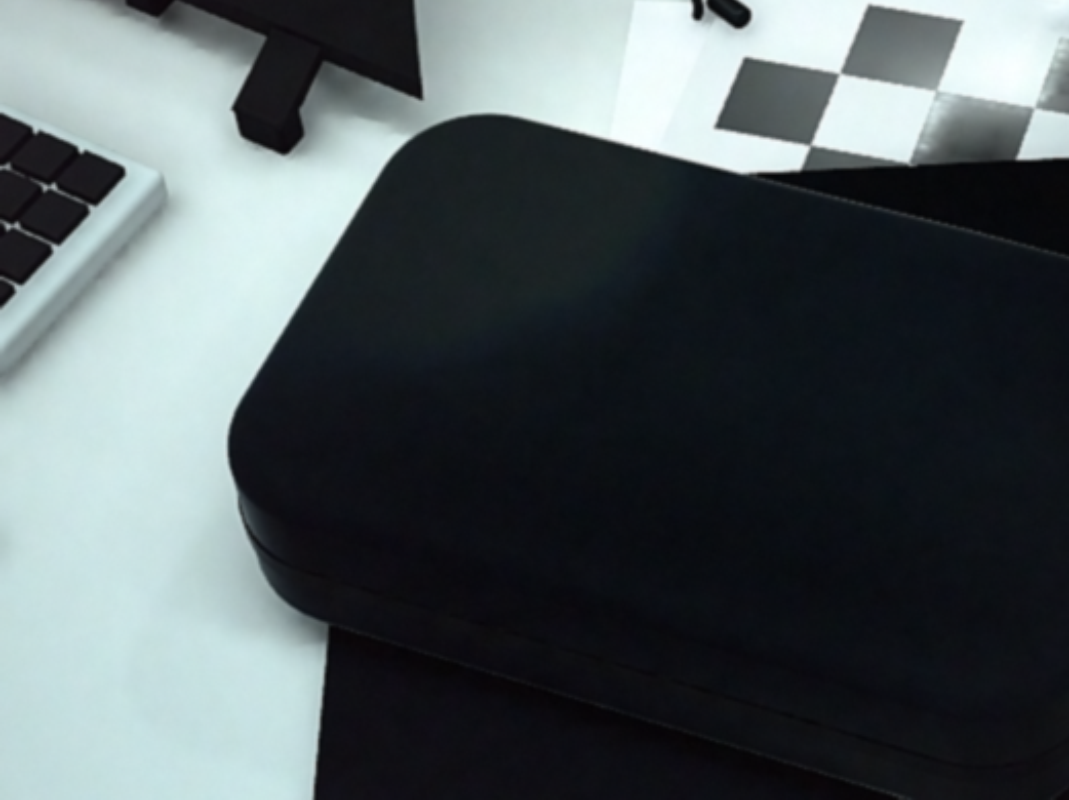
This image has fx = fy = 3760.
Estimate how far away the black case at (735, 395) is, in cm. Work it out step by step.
True span ≈ 16.6 cm
Endpoints: (637, 717), (798, 189)
Span in pixels = √((798 − 637)² + (717 − 189)²) = 552 px
Depth = focal length × true span ÷ span in pixels = 3760 × 16.6 ÷ 552 = 113.1 cm
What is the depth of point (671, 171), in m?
1.13
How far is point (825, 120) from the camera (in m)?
1.23
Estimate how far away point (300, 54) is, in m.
1.23
